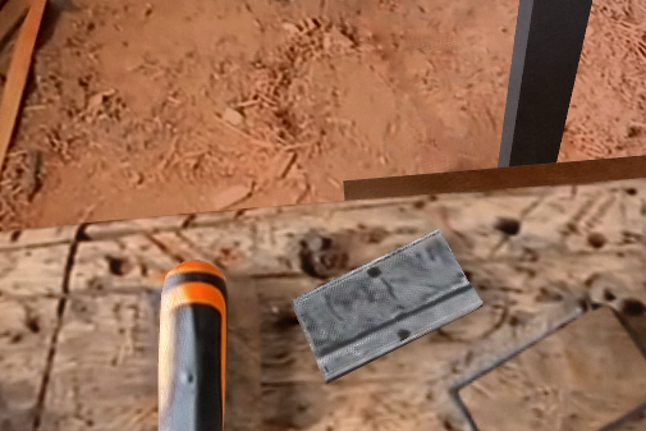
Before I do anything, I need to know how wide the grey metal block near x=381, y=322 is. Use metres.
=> Roughly 0.046 m
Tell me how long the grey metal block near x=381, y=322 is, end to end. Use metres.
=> Roughly 0.083 m
